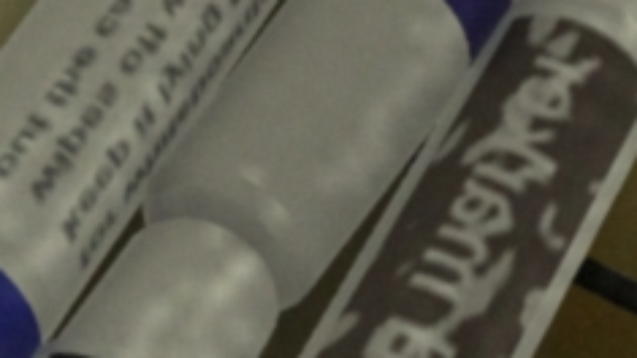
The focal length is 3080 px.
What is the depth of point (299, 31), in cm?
27.8
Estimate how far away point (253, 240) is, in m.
0.27
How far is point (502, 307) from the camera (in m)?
0.27
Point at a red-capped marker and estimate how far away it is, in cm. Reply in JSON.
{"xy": [527, 177], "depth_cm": 27.4}
